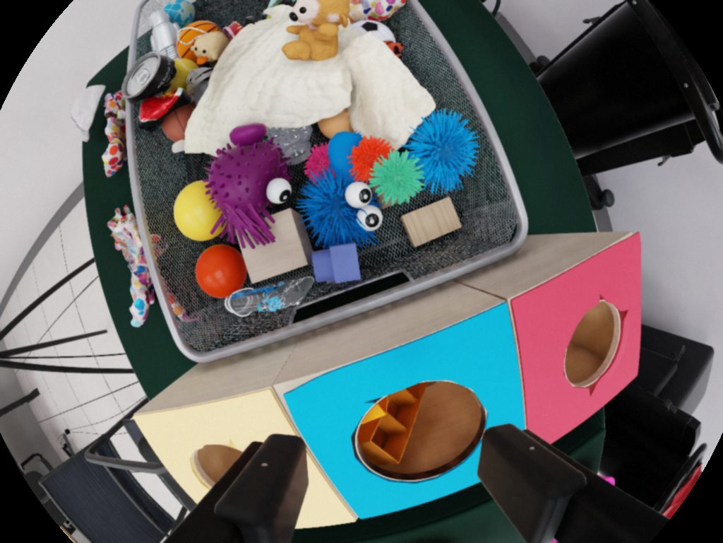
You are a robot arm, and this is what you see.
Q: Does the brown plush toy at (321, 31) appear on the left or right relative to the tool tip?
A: left
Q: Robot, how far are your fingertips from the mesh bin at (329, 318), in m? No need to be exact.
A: roughly 0.14 m
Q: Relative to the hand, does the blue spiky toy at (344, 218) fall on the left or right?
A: left
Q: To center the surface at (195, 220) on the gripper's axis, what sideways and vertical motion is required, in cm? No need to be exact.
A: left: 16 cm, up: 11 cm
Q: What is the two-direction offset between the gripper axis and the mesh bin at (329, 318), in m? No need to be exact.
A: left: 0.03 m, up: 0.03 m
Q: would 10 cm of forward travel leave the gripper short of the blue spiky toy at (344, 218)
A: yes
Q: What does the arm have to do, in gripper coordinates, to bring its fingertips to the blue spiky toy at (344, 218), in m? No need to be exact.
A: left: 0.02 m, up: 0.11 m, forward: 0.14 m
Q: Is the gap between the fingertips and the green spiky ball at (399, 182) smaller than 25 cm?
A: yes
